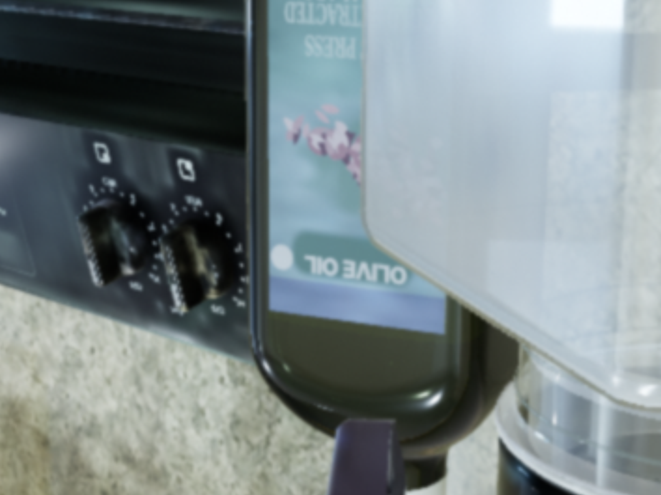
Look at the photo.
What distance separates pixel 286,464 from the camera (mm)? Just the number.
859

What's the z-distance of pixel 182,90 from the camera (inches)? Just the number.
29.8

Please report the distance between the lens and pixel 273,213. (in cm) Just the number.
36.2

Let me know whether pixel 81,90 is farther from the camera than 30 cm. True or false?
True

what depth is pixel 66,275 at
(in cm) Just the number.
85.5

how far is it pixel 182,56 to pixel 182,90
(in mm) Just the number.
20

